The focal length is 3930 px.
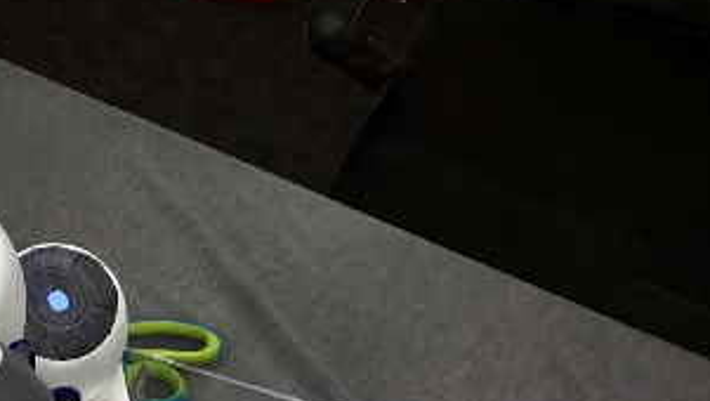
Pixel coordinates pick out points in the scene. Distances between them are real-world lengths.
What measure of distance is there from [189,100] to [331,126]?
14.8 centimetres

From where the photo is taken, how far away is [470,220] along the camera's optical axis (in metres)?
3.280

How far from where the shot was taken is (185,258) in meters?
2.836

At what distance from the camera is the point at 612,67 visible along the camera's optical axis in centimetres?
345.5

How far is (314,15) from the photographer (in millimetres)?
3252

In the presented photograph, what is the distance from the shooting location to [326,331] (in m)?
2.795

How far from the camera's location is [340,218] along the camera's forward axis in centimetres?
288.4

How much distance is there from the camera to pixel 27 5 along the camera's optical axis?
162.05 inches

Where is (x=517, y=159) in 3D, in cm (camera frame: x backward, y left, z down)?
(-334.6, -13.8, -3.5)

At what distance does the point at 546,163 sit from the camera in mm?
3345

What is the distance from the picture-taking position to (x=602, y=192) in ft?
10.904

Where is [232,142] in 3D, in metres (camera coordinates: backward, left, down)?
(-3.998, 0.125, -0.059)

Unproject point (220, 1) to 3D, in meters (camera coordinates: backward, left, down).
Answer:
(-4.119, 0.141, -0.209)

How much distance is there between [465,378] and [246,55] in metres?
1.361

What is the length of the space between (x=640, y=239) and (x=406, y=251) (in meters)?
0.462
